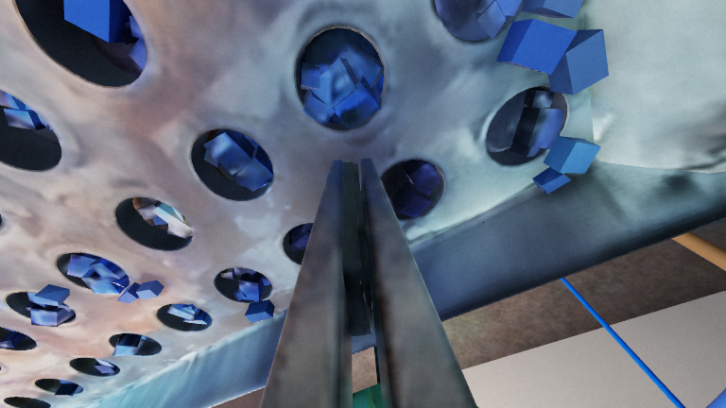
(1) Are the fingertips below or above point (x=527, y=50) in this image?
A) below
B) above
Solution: A
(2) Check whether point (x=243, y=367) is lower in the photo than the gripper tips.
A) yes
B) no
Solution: A
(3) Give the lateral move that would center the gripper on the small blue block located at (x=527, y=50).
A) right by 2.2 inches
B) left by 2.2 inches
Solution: A
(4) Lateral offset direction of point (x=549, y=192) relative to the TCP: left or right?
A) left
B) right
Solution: B
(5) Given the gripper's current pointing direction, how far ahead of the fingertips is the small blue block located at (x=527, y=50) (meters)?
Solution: 0.017 meters
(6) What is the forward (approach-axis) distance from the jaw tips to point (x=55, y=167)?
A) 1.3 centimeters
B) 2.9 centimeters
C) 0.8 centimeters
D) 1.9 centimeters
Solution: B
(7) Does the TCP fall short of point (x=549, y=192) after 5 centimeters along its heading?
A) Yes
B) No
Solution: B
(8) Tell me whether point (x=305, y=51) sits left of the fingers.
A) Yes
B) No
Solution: A
